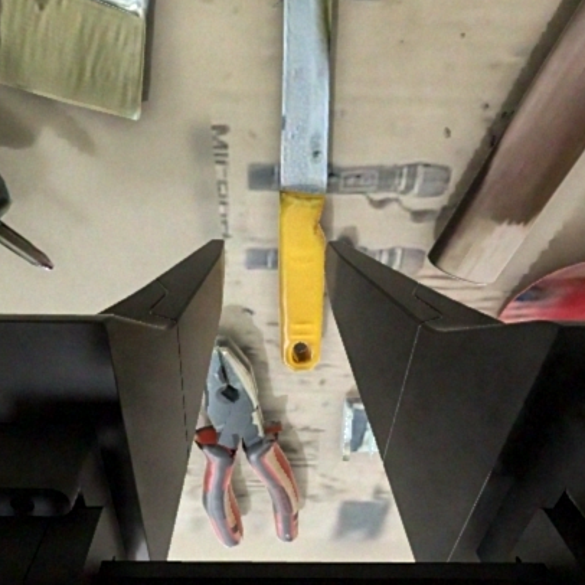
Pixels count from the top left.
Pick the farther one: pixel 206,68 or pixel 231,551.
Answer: Pixel 231,551.
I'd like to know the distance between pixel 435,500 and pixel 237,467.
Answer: Around 25.7 centimetres.
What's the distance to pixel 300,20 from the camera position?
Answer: Around 11.6 centimetres.
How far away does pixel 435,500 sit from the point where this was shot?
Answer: Around 6.9 centimetres.
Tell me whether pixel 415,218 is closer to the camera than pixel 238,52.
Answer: No.
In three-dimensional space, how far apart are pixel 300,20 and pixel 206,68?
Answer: Around 4.1 centimetres.
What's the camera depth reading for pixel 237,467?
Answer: Around 29.8 centimetres.
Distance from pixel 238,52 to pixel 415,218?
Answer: Around 11.5 centimetres.
